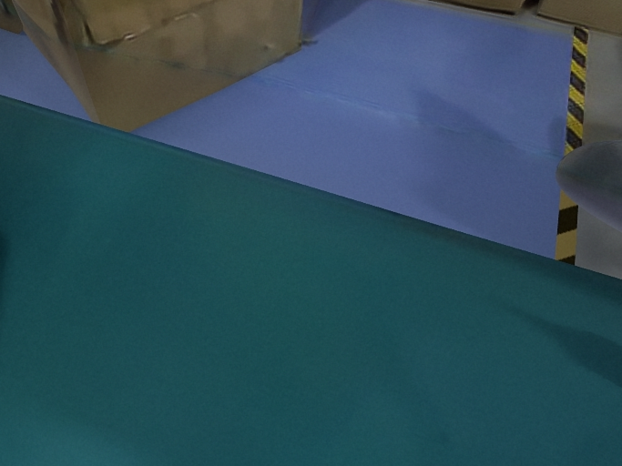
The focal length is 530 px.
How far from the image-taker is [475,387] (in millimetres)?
336

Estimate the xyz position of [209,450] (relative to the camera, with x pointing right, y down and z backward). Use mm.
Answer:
(-60, 128, -301)

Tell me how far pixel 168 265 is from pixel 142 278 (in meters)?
0.020

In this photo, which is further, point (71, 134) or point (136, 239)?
point (71, 134)

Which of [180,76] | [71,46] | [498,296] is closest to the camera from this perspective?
[498,296]

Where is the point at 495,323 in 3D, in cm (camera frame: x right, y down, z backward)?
(12.6, 6.2, -36.4)

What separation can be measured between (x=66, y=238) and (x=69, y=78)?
1.272 m

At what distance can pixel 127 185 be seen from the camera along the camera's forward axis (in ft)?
1.357

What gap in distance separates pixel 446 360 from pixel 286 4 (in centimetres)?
147.5

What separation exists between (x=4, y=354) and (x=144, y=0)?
3.744 feet

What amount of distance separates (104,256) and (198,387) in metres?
0.124

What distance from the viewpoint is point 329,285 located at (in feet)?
1.222

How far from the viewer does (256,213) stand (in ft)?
1.331

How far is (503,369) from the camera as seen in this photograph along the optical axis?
0.345 metres

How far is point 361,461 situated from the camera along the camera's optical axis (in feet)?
0.998

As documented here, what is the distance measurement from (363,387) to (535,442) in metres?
0.106

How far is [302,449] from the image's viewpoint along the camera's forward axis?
306 millimetres

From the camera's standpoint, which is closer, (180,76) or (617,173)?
(617,173)

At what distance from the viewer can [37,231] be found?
0.382m

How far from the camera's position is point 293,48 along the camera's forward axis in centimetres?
173.6

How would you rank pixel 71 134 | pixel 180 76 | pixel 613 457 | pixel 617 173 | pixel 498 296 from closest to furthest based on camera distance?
pixel 613 457, pixel 498 296, pixel 71 134, pixel 617 173, pixel 180 76

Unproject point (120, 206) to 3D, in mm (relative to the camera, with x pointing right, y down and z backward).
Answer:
(-147, -20, -401)

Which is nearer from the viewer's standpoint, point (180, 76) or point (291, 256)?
point (291, 256)
